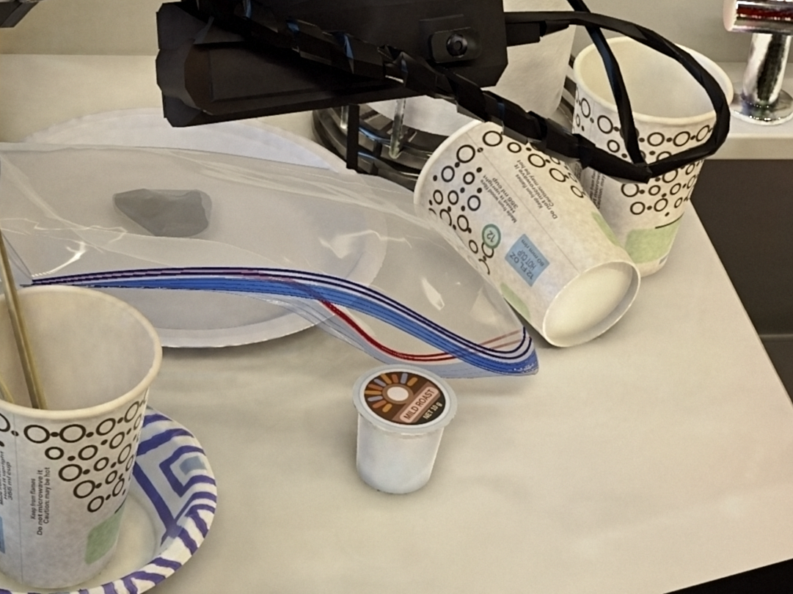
**Question:** Along whichever side is longest, how long is the white coffee pod near (393, 403)? Tell me briefly.
**Answer:** Around 2.4 inches, longest side.

**Question:** camera to the white coffee pod near (393, 403) distance pls
Tell me briefly.
**Answer:** 37.9 inches, roughly.

